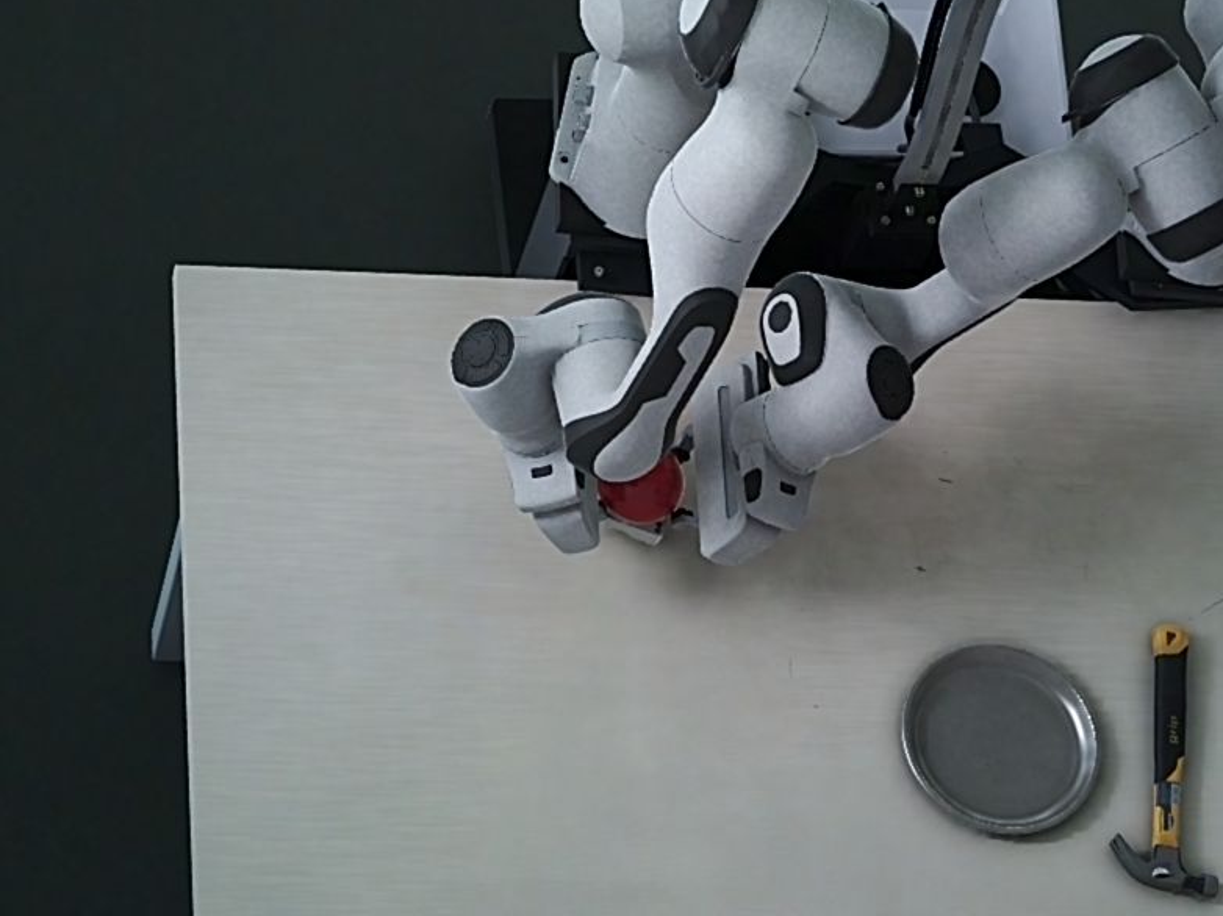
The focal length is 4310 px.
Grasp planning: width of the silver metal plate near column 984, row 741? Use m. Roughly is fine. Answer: 0.2
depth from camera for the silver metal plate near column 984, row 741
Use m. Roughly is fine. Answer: 4.2
